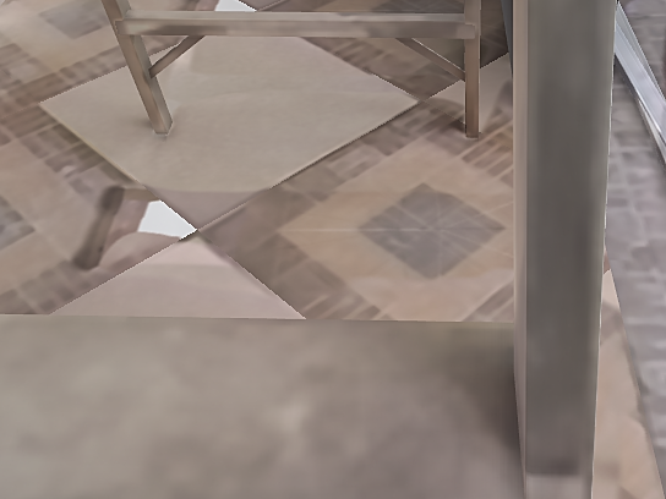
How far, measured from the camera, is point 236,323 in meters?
0.30

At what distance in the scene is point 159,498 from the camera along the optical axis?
0.25m

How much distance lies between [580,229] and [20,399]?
198 millimetres

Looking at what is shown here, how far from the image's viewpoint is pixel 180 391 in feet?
0.93

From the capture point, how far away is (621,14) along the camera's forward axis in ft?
4.42

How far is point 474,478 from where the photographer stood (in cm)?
24.7

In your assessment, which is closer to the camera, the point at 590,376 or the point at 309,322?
the point at 590,376

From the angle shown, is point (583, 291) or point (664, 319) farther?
point (664, 319)

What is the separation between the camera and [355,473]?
0.25 m

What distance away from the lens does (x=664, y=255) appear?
933 mm

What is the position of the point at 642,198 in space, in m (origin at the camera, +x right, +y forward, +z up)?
(0.403, 1.011, 0.067)

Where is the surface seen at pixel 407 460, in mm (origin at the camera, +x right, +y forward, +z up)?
(24, 254, -68)

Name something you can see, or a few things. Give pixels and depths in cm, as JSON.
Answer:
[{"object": "step ladder", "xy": [258, 442], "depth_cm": 26.5}]

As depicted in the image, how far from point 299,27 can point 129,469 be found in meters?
0.76

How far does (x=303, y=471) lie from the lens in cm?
25.5

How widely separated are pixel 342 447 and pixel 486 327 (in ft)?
0.24

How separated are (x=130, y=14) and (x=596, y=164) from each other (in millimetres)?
872
